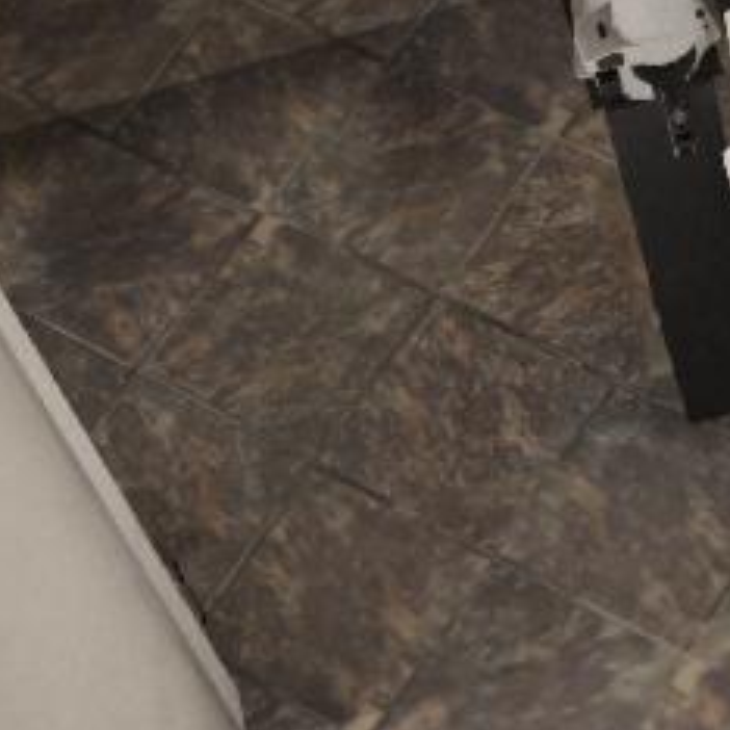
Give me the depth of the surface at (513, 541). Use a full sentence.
The surface at (513, 541) has a depth from the camera of 14.8 feet.

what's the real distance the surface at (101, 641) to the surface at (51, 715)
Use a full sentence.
The segment joining the surface at (101, 641) and the surface at (51, 715) has a length of 1.2 feet.

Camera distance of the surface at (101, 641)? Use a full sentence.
Seen from the camera, the surface at (101, 641) lies at a depth of 12.1 feet.

